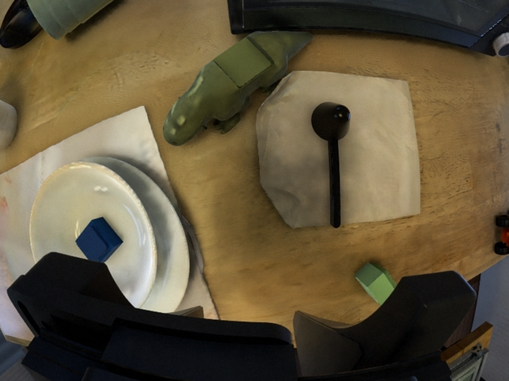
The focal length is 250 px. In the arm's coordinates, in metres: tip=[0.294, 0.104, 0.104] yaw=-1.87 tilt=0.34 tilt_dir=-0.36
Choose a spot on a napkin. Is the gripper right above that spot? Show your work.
Napkin: at (386, 184)
Going straight down, the gripper lands at: (248, 272)
Offset right in the picture ≈ 0.129 m
Offset up in the picture ≈ 0.089 m
Picture right, in the arm's axes = (cos(yaw), sin(yaw)) = (cos(-1.87), sin(-1.87)) = (-0.295, -0.956)
Picture up, in the arm's axes = (-sin(yaw), cos(yaw)) = (0.956, -0.295)
Move = offset right · picture right + offset up · picture up = 0.129 · (-0.295, -0.956) + 0.089 · (0.956, -0.295) = (0.047, -0.150) m
Target = tip + move = (0.294, 0.104) + (0.047, -0.150) = (0.341, -0.046) m
Length of the move = √(0.047² + (-0.150)²) = 0.157 m
Lined up (within 0.02 m)? 0.157 ≥ 0.02, so no
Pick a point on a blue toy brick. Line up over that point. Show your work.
Blue toy brick: at (93, 247)
Going straight down, the gripper lands at: (248, 272)
Offset right in the picture ≈ -0.138 m
Offset up in the picture ≈ 0.019 m
Picture right, in the arm's axes = (cos(yaw), sin(yaw)) = (cos(-1.87), sin(-1.87)) = (-0.295, -0.956)
Picture up, in the arm's axes = (-sin(yaw), cos(yaw)) = (0.956, -0.295)
Move = offset right · picture right + offset up · picture up = -0.138 · (-0.295, -0.956) + 0.019 · (0.956, -0.295) = (0.059, 0.126) m
Target = tip + move = (0.294, 0.104) + (0.059, 0.126) = (0.353, 0.230) m
Length of the move = √(0.059² + 0.126²) = 0.139 m
Lined up before the move (within 0.02 m)? 0.139 ≥ 0.02, so no
